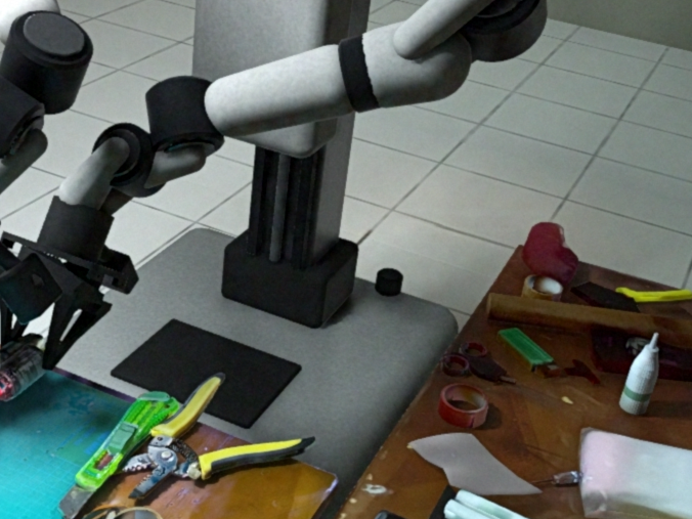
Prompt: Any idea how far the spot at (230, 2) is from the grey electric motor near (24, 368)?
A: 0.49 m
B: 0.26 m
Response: A

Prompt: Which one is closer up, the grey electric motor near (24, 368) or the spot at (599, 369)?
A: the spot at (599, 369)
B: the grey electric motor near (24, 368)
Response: B

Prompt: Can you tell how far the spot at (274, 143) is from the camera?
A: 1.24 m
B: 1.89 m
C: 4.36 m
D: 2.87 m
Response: A

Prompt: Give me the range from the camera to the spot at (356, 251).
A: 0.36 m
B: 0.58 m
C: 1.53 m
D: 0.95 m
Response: C

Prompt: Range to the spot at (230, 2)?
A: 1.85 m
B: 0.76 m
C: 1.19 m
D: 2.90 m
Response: C

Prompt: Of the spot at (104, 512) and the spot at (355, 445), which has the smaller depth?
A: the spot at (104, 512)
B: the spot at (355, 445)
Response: A

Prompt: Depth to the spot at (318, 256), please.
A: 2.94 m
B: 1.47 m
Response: B

